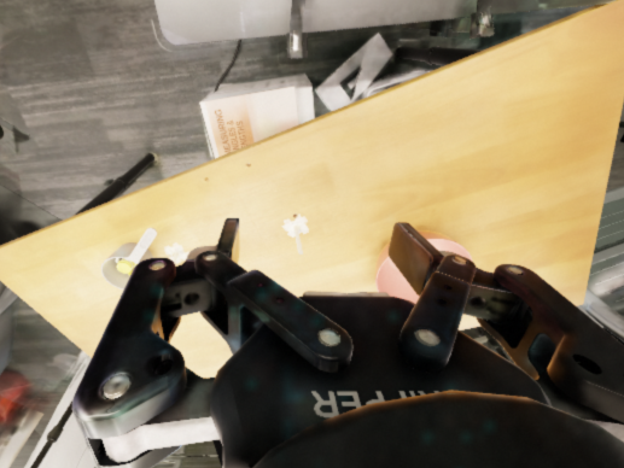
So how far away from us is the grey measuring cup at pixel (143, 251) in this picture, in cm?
49.6 cm

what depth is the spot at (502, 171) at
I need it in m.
0.544 m

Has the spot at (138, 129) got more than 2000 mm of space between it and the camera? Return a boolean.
false

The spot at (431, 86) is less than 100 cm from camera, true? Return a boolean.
true

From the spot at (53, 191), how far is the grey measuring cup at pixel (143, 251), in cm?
118.6 cm

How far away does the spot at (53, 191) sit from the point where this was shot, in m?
1.207 m

